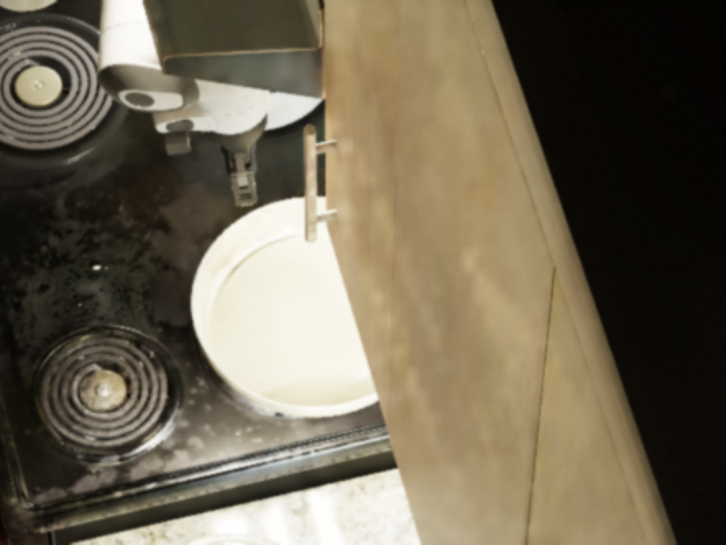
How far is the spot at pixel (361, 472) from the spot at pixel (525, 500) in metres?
1.37 m
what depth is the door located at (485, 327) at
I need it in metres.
2.79 m
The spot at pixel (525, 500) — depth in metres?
2.78 m
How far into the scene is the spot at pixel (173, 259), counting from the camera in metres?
4.21 m
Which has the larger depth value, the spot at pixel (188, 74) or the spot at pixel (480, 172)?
The spot at pixel (188, 74)
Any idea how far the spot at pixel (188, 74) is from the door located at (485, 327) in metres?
0.74 m
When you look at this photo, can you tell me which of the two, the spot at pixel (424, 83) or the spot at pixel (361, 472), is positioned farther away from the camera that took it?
The spot at pixel (361, 472)
